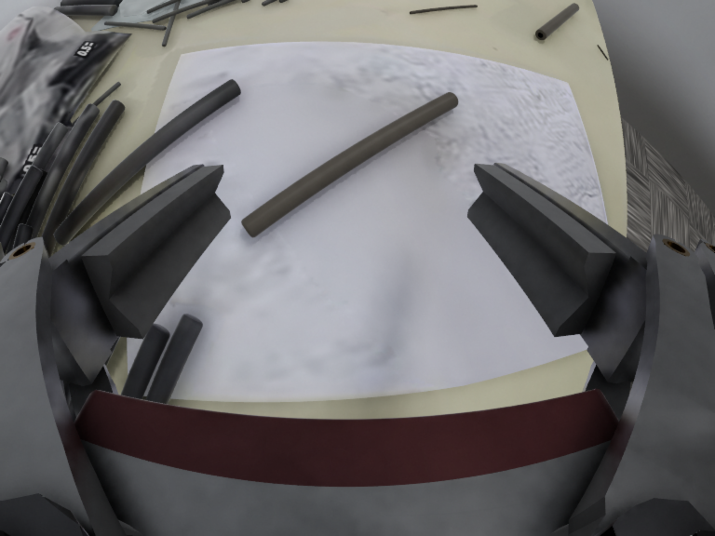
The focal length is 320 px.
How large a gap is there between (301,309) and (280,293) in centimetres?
1.2

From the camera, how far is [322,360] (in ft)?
0.467

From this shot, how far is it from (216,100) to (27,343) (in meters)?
0.167

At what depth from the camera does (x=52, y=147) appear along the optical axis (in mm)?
133

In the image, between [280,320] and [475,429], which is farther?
[280,320]

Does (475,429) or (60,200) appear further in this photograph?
(60,200)

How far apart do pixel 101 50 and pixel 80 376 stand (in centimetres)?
25.0

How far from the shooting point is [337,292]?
0.485 ft

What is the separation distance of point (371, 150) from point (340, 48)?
0.084 meters

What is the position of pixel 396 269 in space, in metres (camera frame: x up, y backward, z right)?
(-0.001, -0.153, 0.018)

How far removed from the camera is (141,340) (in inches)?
5.21

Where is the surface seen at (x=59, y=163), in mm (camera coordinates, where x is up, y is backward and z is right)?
(64, -130, -181)

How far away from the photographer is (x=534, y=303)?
0.064 meters

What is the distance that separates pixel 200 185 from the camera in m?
0.081

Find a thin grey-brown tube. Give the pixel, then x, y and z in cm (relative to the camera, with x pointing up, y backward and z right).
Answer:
(290, 201), at (3.0, -14.1, -3.0)

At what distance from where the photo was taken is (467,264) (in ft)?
0.517

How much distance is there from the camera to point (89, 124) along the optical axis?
0.462 ft

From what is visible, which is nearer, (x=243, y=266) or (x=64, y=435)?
(x=64, y=435)
